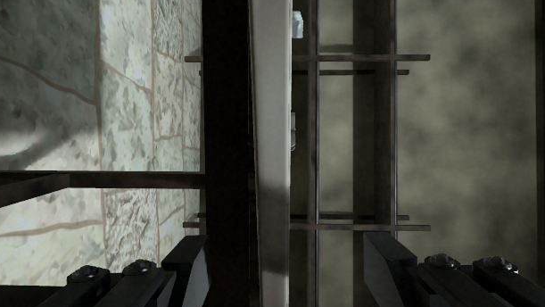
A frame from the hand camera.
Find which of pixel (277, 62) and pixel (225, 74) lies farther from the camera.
Pixel (225, 74)

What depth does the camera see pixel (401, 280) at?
~7.2 centimeters

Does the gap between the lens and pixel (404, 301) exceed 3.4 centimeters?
Yes

